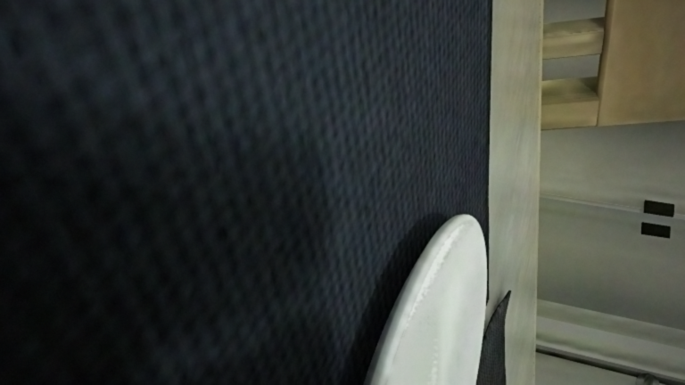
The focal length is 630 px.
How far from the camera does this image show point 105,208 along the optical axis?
0.075 meters

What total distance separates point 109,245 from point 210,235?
21 millimetres

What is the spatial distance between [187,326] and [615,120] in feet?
1.659

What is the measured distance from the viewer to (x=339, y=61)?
0.127 meters

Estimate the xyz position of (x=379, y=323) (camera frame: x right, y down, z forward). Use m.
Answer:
(0.010, 0.037, 0.178)

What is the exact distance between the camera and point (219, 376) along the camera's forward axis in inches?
4.13

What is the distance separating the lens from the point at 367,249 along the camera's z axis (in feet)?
0.523

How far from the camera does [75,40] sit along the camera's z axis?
0.221ft

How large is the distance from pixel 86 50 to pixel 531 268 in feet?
1.700

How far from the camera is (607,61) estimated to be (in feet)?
1.597

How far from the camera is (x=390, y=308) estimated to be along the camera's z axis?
7.29 inches

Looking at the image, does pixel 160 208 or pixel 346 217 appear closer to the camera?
pixel 160 208

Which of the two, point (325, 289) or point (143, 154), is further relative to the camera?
point (325, 289)

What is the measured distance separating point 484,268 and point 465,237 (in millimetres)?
38

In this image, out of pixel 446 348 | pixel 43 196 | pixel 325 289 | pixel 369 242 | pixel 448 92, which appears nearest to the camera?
pixel 43 196

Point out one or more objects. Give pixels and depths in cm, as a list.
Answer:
- small white plate [447, 283]: 21.7 cm

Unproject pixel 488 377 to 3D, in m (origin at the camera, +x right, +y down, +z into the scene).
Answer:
(0.091, 0.116, 0.396)

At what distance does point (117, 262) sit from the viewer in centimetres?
7.9
